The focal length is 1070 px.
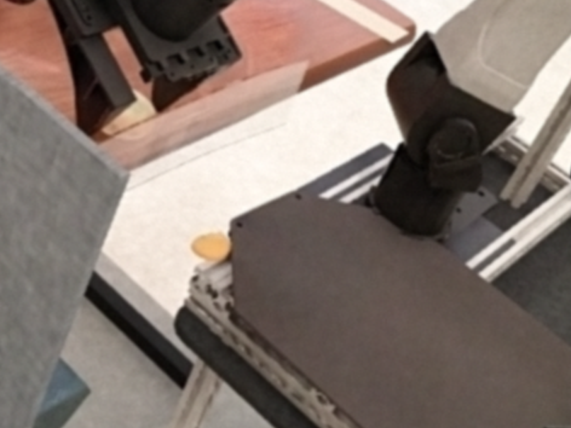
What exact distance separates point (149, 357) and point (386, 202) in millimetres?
777

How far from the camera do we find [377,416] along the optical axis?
2.193 feet

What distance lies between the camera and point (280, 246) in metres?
0.763

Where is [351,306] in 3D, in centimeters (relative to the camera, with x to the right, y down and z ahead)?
(4.5, 6.3, 74.0)

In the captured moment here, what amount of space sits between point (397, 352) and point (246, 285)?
109mm

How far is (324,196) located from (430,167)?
0.103 metres

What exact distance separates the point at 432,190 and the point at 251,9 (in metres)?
0.310

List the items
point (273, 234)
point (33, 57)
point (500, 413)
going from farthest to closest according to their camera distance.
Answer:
point (33, 57) → point (273, 234) → point (500, 413)

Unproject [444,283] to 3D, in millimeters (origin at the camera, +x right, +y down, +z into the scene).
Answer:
(114, 50, 793)

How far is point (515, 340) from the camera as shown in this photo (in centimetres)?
77.1

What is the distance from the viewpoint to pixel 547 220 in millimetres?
922

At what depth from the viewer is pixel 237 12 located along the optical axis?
3.277 feet

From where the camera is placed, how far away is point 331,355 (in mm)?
696

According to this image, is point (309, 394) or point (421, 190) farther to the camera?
point (421, 190)

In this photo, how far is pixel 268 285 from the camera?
72.7 cm

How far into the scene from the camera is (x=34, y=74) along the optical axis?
0.824 metres

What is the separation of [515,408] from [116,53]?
0.423 meters

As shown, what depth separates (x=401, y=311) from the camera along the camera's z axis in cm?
75.3

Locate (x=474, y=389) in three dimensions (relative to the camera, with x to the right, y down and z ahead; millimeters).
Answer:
(123, 114, 717)

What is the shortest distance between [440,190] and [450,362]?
0.135m

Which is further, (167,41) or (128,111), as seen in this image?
(128,111)

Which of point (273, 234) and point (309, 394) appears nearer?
point (309, 394)

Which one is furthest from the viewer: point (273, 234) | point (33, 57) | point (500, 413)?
point (33, 57)
